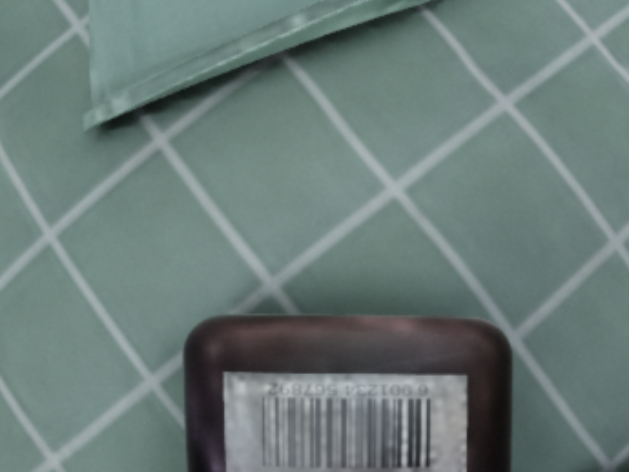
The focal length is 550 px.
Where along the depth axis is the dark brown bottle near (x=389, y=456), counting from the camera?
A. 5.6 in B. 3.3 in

B.

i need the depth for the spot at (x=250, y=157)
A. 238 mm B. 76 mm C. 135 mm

C.

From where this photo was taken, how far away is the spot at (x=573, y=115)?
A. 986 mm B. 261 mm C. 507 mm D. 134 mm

D.

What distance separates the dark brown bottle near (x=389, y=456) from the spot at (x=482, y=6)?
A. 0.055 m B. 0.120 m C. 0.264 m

B.

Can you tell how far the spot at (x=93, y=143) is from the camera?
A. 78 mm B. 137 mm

B.

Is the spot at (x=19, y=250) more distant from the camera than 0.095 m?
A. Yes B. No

A.

